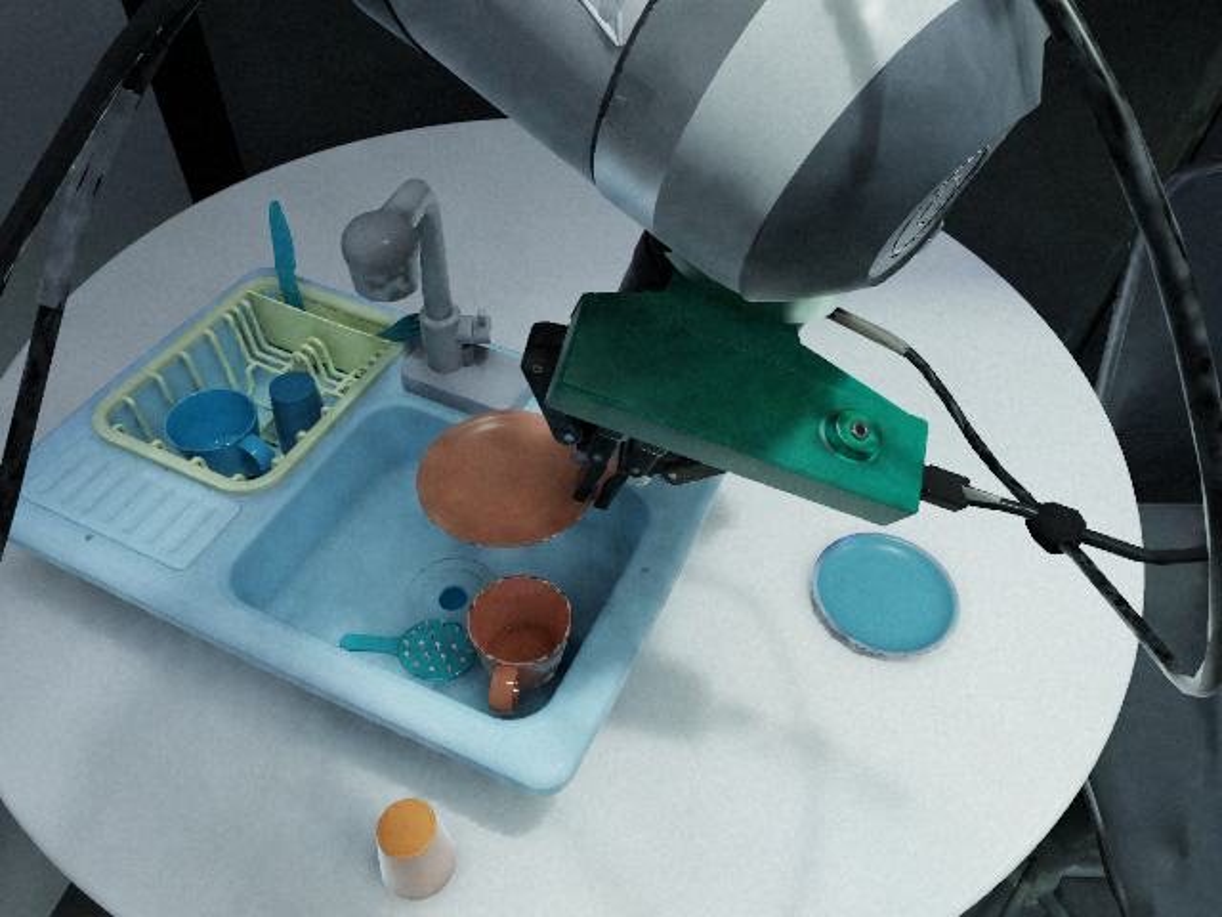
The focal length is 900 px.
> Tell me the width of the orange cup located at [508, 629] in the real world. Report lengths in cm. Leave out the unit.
5.2
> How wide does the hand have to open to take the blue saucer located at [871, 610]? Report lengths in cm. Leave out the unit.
9.9
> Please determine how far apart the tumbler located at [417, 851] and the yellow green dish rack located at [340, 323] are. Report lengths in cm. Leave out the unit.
37.5
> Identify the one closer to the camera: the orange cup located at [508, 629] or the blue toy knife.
orange cup
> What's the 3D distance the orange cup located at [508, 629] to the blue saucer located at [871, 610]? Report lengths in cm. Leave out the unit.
24.8
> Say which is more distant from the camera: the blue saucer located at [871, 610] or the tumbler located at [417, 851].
blue saucer
